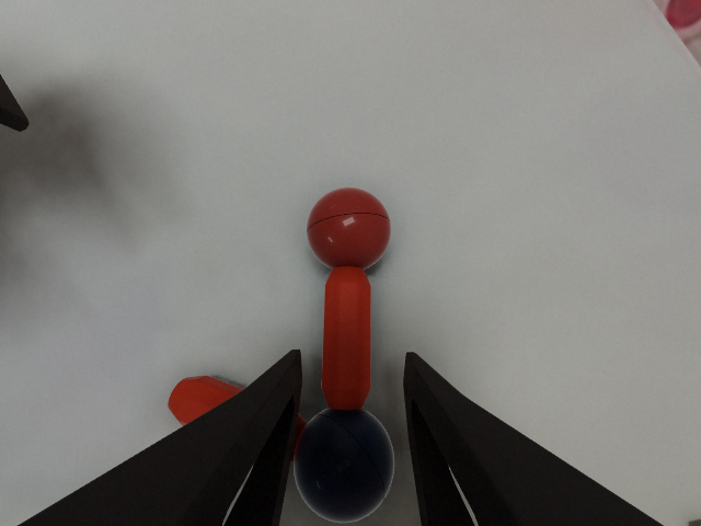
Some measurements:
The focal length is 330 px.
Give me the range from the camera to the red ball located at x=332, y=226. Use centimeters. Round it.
Around 12 centimeters
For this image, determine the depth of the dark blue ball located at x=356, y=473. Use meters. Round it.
Around 0.10 meters
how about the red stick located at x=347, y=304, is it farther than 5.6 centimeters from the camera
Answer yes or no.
Yes
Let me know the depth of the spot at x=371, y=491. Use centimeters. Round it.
Around 10 centimeters
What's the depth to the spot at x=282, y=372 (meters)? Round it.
Around 0.09 meters
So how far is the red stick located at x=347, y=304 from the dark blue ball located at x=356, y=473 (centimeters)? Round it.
Around 5 centimeters
